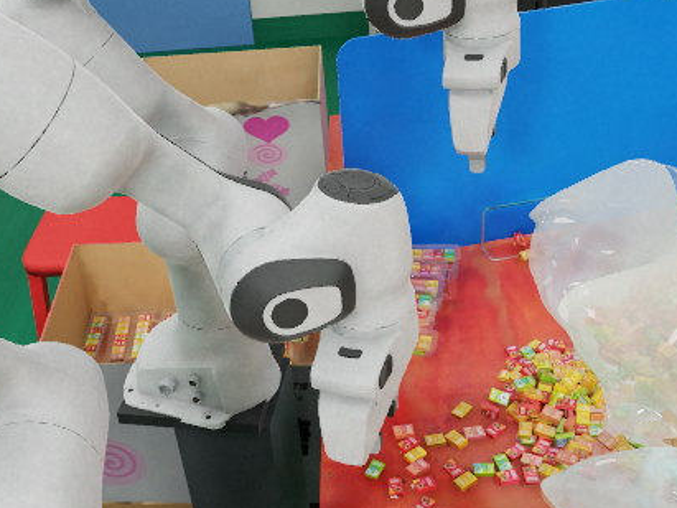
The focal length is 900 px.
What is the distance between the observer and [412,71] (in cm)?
132.1

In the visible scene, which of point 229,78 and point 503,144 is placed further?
point 229,78

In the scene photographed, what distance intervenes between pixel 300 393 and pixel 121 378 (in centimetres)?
29.3

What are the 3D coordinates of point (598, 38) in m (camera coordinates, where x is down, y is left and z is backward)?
(-0.322, -0.389, -1.356)

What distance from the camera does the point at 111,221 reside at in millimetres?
2151

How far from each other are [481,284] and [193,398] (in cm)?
50.6

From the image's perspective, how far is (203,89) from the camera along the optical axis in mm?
2533

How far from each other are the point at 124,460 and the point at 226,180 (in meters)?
0.87

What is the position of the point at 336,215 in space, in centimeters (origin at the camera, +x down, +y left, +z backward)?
(-3.3, 0.2, -75.6)

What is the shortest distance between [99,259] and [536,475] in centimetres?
96.7

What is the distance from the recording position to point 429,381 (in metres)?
1.28

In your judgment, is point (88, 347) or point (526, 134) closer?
point (526, 134)

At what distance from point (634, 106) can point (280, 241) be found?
2.889ft

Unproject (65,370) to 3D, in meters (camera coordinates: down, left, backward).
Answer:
(0.097, 0.228, -0.740)

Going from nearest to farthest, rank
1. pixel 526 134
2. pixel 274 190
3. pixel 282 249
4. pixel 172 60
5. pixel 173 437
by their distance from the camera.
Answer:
1. pixel 282 249
2. pixel 274 190
3. pixel 526 134
4. pixel 173 437
5. pixel 172 60

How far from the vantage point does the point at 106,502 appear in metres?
1.61

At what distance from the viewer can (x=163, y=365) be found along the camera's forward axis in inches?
47.69

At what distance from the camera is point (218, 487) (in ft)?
4.33

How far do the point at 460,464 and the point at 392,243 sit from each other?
1.559 feet

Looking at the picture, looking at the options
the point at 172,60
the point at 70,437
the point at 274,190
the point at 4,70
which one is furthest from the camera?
the point at 172,60

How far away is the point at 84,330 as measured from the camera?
1.74m

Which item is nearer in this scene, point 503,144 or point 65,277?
point 503,144

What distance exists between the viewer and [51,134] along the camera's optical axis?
612mm
